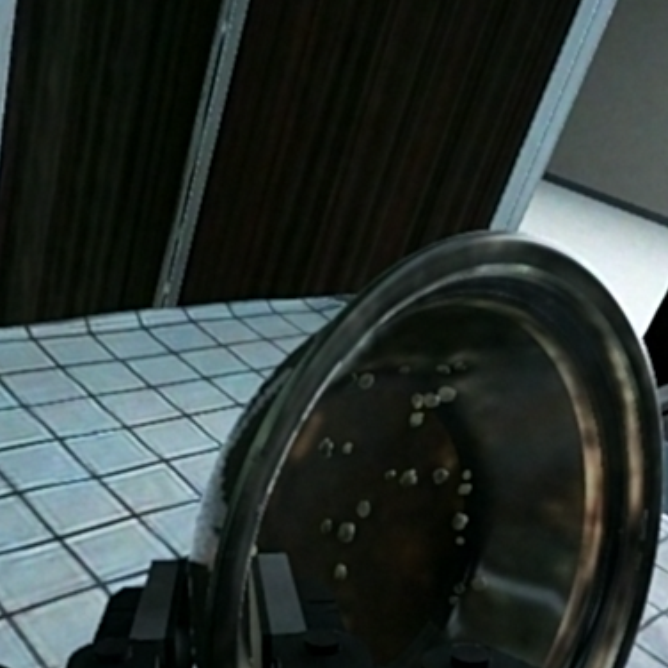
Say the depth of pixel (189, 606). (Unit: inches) 5.7 inches
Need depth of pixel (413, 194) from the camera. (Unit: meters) 1.185 meters
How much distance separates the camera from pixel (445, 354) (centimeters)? 19.3 centimeters
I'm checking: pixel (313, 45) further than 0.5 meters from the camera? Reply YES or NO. YES
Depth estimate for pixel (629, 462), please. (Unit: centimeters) 20.8 centimeters
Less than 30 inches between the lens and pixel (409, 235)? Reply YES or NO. NO
